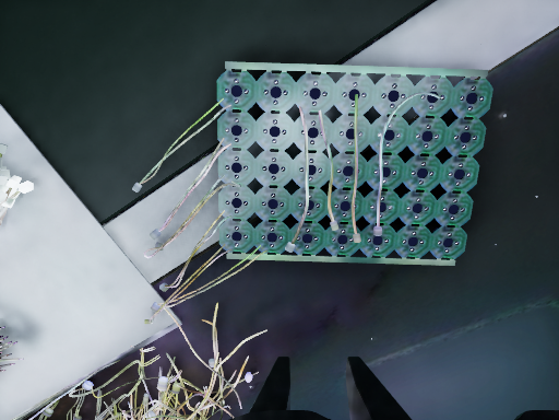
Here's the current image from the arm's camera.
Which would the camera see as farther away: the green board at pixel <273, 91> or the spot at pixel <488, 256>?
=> spot at pixel <488, 256>
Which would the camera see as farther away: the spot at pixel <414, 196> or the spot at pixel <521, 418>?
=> spot at pixel <414, 196>
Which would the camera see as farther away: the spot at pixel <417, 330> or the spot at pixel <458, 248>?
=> spot at pixel <417, 330>
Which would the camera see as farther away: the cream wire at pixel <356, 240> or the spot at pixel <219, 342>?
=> spot at pixel <219, 342>
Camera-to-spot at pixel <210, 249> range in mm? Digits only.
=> 247
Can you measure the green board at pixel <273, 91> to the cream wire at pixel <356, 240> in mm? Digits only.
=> 85
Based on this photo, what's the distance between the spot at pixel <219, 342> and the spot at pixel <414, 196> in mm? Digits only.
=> 147
